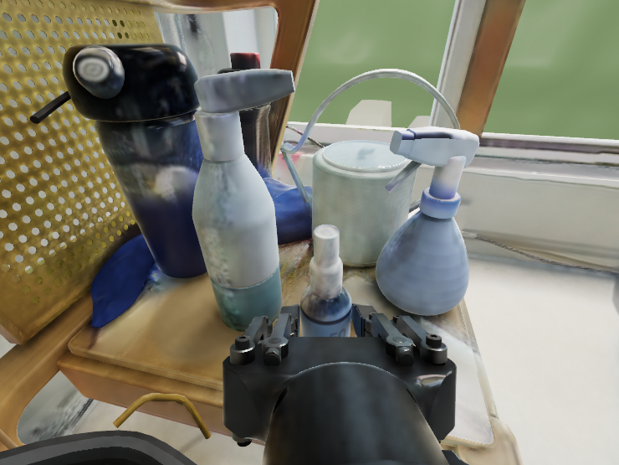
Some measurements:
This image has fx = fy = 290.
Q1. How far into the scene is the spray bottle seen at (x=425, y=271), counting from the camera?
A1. 26.0 centimetres

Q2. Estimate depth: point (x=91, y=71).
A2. 19.8 centimetres

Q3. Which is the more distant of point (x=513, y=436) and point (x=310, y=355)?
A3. Point (x=513, y=436)

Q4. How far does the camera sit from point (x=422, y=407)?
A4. 9.4 centimetres

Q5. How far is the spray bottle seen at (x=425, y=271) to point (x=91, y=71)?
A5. 30.0 centimetres

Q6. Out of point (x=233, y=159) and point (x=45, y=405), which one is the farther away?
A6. Point (x=45, y=405)

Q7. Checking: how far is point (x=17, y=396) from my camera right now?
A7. 23.8 centimetres

